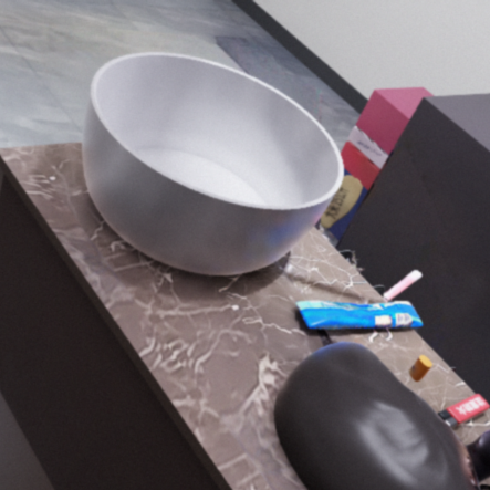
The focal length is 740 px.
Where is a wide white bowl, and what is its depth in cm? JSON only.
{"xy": [156, 180], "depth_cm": 74.5}
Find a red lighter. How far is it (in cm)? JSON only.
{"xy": [479, 407], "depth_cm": 83.1}
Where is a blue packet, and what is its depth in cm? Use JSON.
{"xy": [343, 312], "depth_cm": 85.6}
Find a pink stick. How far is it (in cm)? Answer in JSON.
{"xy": [412, 279], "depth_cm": 132.6}
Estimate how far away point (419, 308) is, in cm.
262.1
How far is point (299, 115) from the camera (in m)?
0.97
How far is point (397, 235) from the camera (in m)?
2.63
